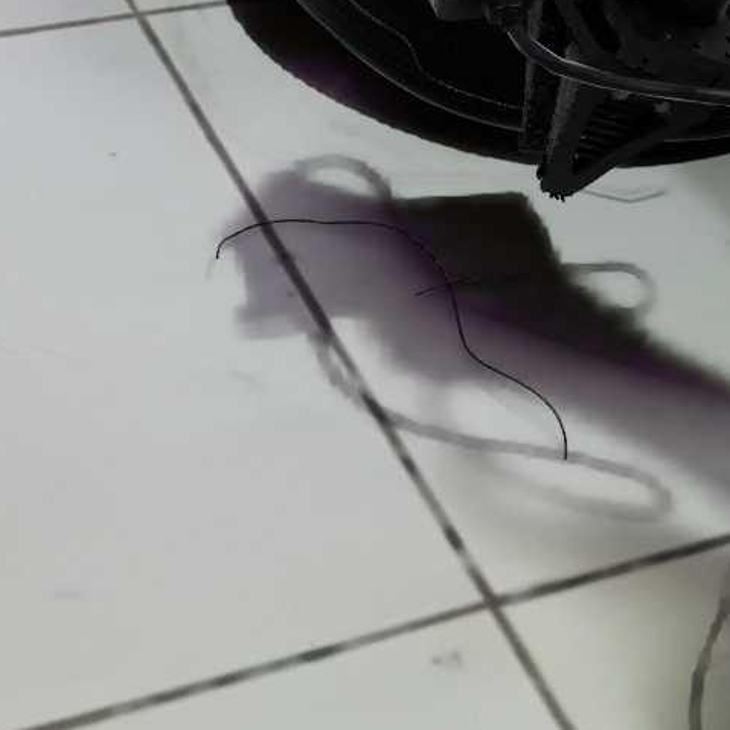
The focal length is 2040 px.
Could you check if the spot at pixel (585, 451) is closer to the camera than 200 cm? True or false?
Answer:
True
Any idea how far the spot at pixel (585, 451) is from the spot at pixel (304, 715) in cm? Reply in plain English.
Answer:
Straight-line distance, the spot at pixel (585, 451) to the spot at pixel (304, 715): 18.3 cm.
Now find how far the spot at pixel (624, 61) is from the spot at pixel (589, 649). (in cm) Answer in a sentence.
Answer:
A straight line from the spot at pixel (589, 649) to the spot at pixel (624, 61) would be 22.8 cm long.
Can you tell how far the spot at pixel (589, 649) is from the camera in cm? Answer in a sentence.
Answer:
From the viewpoint of this photo, the spot at pixel (589, 649) is 76.0 cm away.
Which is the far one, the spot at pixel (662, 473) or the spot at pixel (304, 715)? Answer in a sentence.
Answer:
Between the spot at pixel (662, 473) and the spot at pixel (304, 715), the object deeper in the scene is the spot at pixel (662, 473).
